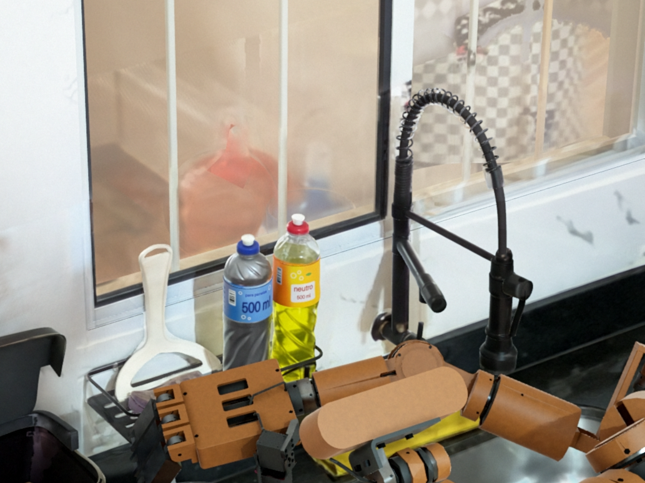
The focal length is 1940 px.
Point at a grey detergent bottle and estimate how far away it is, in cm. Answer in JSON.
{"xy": [253, 329], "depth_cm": 256.3}
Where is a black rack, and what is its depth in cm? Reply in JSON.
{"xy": [128, 420], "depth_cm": 255.4}
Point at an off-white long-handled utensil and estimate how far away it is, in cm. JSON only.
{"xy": [156, 282], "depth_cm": 258.7}
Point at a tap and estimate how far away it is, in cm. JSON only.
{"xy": [395, 330], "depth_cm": 282.6}
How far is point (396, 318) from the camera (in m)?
2.817
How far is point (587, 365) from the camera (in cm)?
304.8
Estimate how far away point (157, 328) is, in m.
2.620
